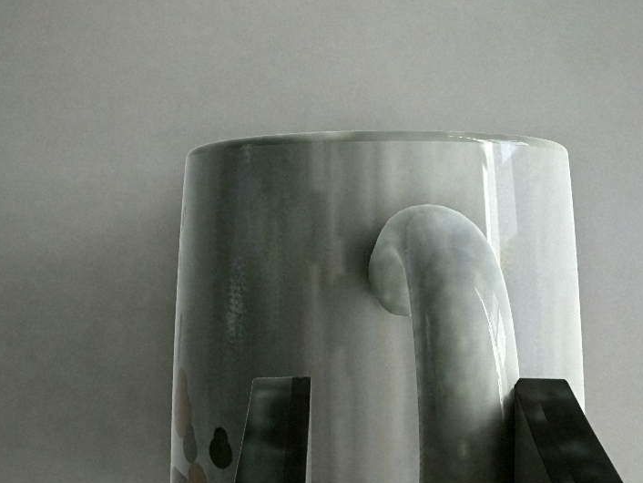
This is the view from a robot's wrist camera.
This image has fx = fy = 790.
> Does point [88, 365] appear closer to the camera than point [224, 356] in this picture?
no
> I'd like to know the distance between point [305, 107] and point [88, 365].
about 0.099 m
> From where this photo was taken, how far away is point [305, 107]?
about 0.228 m
> Out of point [86, 51] and point [392, 372], which is closer in?
point [392, 372]
> Say the depth of point [379, 395].
about 0.140 m
